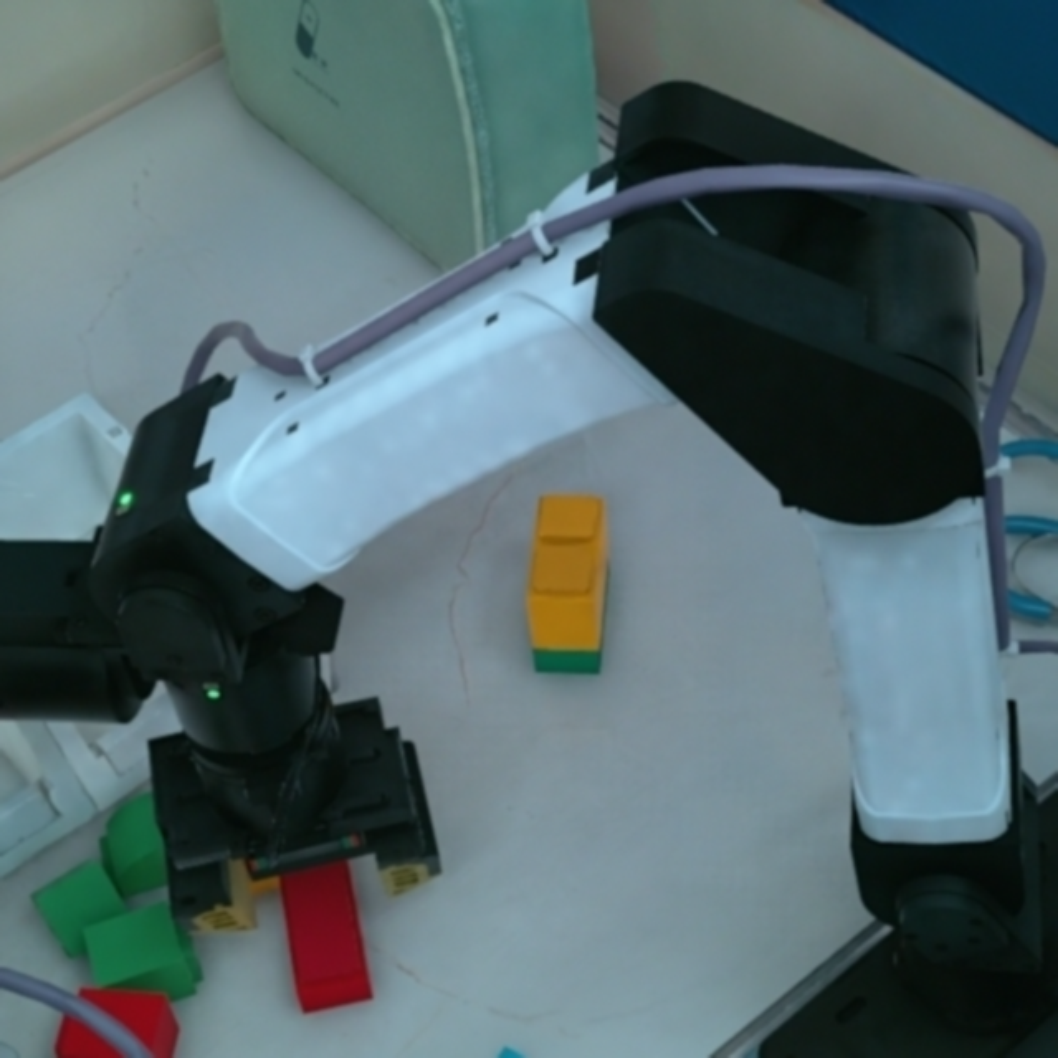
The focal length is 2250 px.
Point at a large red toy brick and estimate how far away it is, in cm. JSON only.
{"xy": [334, 915], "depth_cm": 99.5}
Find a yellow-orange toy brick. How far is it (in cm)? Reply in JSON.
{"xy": [567, 579], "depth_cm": 105.6}
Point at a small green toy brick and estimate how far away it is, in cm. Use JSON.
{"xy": [91, 905], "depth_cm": 101.0}
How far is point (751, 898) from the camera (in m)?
1.010
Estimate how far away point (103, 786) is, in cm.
103.5
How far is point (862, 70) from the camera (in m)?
1.221
